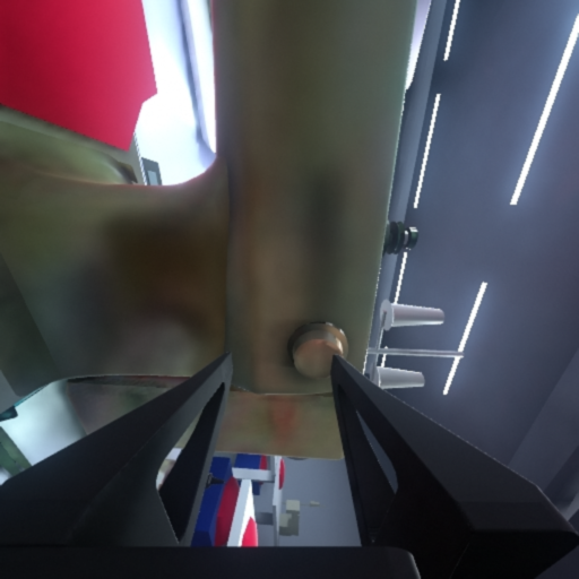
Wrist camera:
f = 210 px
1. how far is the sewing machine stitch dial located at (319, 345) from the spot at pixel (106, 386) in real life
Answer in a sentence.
The 3D distance between the spot at pixel (106, 386) and the sewing machine stitch dial located at (319, 345) comes to 16.8 cm.
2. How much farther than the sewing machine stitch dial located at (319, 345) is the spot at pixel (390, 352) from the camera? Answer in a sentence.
The spot at pixel (390, 352) is more remote from the camera than the sewing machine stitch dial located at (319, 345) by 42.8 cm.
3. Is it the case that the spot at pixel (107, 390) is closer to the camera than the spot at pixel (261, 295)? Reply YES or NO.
NO.
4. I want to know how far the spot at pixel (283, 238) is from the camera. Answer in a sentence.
Measured from the camera, the spot at pixel (283, 238) is 11.4 cm away.
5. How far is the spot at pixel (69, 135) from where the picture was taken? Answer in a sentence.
Measured from the camera, the spot at pixel (69, 135) is 16.5 cm away.
